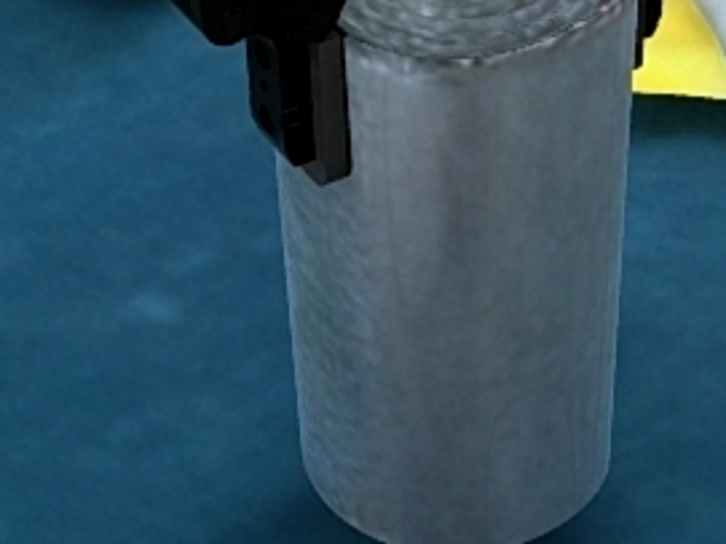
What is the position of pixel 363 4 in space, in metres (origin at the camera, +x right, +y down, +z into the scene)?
(0.000, -0.054, 0.865)

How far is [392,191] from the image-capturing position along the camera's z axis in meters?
0.870

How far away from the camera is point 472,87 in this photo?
0.849 metres

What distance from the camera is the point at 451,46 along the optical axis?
2.789 ft

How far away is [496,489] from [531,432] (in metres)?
0.016

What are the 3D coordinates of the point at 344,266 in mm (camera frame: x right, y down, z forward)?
(-4, -1, 893)

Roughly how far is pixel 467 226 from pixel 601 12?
52 millimetres

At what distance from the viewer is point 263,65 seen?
86.2cm

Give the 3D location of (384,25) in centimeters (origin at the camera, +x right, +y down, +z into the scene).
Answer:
(0.4, -4.9, 85.6)

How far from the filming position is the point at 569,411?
91.8 cm

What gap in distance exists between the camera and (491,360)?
896 millimetres

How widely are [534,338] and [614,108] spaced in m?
0.054

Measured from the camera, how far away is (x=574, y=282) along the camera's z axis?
896mm

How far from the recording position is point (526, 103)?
2.808 feet

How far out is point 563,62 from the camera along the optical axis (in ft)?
2.807
